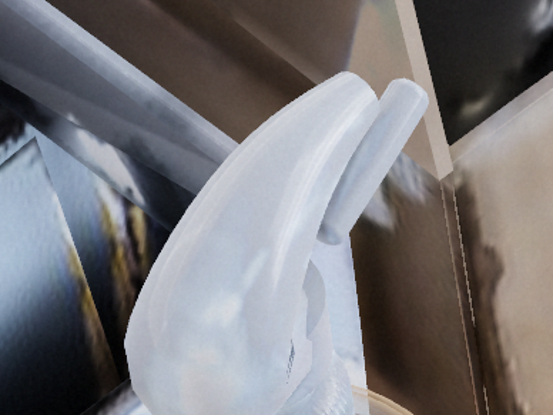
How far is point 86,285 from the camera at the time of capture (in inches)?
26.72

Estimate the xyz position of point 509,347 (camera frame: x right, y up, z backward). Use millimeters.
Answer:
(38, -23, -701)

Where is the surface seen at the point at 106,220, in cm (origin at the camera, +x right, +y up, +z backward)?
(-2.8, -0.2, -71.1)

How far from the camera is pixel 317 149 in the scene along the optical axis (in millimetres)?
579

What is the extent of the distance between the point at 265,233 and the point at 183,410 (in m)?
0.026

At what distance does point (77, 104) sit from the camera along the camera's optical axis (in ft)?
2.306

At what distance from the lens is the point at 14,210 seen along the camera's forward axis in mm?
686

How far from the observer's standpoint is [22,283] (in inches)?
26.74

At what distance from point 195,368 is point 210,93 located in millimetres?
155

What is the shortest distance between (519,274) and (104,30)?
3.63 inches

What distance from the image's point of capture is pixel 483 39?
734 millimetres

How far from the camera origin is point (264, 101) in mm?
705

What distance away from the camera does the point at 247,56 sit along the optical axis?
70.0cm

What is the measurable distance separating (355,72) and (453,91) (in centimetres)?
6.6

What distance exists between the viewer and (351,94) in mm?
585

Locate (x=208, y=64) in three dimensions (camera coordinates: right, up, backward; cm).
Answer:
(-1.1, 2.4, -71.4)

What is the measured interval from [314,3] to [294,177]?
0.089 metres
